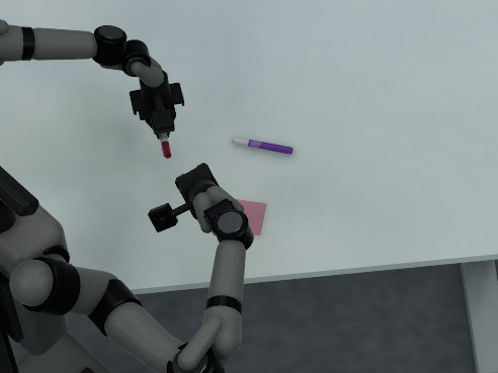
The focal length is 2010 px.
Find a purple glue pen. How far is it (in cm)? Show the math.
Location: (262, 146)
Edge pixels: (248, 142), (293, 151)
Span in the image = sqrt((293 - 248)**2 + (151 - 142)**2) = 46 px
Actual span ~ 9.5 cm
Distance = focal length * actual span / span in the image = 2010 * 9.5 / 46 = 415.1 cm
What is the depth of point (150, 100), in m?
3.924
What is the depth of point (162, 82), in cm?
390.5
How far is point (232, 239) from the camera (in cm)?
356.3
